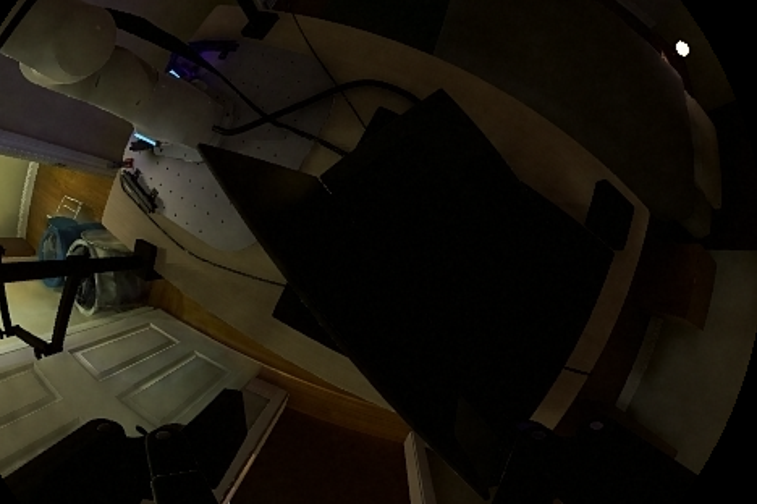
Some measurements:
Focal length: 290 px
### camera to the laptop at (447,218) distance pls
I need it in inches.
About 14.4 inches

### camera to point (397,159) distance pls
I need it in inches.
About 14.6 inches

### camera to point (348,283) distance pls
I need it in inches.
About 8.5 inches

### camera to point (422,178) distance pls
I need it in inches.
About 14.4 inches

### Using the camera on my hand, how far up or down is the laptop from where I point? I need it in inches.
Up by 4.8 inches

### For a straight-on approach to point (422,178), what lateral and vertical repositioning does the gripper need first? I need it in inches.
Right by 3.9 inches, up by 6.9 inches

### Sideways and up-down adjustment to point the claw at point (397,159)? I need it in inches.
Right by 2.5 inches, up by 8.0 inches

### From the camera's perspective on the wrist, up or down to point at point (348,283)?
Up

